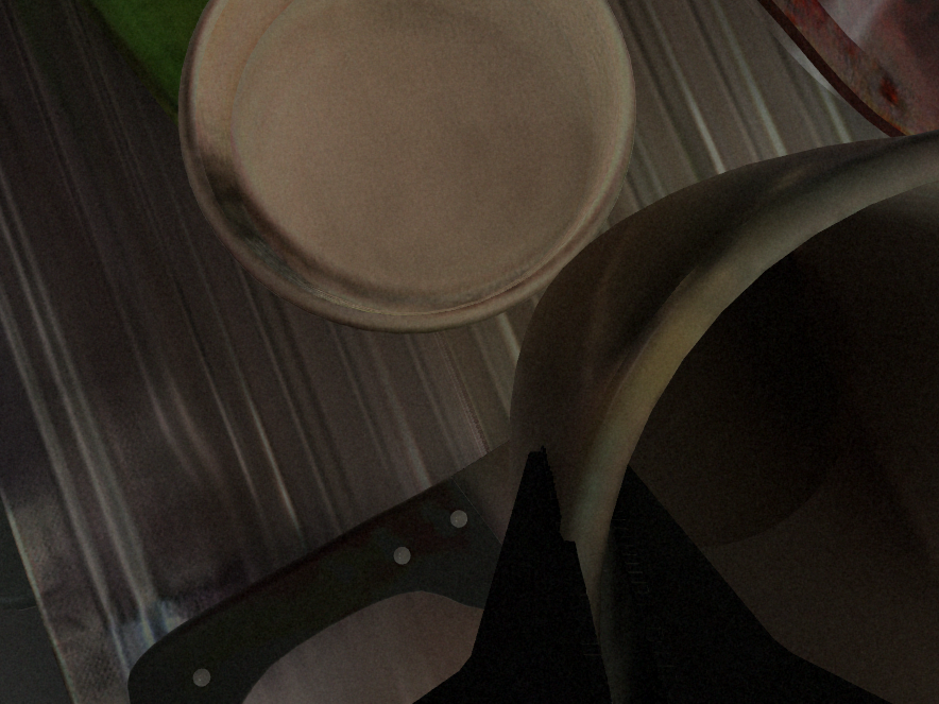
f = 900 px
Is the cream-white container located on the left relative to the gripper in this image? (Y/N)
Y.
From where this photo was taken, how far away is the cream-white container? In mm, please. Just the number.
243
